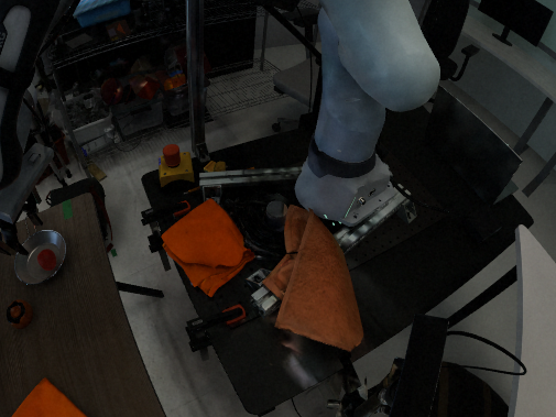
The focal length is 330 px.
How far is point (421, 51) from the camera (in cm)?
31.5
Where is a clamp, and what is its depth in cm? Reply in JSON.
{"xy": [198, 325], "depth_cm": 53.5}
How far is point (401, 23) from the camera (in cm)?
30.9
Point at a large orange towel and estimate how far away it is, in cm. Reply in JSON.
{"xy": [325, 308], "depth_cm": 53.9}
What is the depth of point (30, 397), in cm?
45.5
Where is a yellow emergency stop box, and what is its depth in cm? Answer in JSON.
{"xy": [181, 166], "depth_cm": 71.8}
